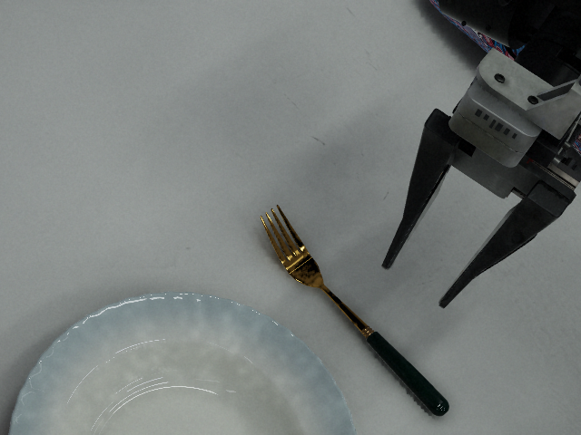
- How far does the spot at pixel (190, 202) lie from the point of view of this shot? In inches, please. Number only.
= 31.0
- What is the depth value of the fork at pixel (302, 274)? In inches, please. Number only.
= 30.5
- What's the distance from my viewpoint to the spot at pixel (487, 360)? In inches, please. Number only.
= 30.6
- depth from camera for the spot at pixel (211, 34)
In inches, please. Number only.
= 34.8
- I'd like the distance from the camera to the spot at pixel (431, 311). In inches, please. Number only.
= 31.1
- Find the distance between the spot at pixel (440, 346) and the camera. In inches, please. Number only.
= 30.5
- In this picture, how far from the camera is the spot at pixel (339, 101)? In inches, please. Number only.
= 34.7
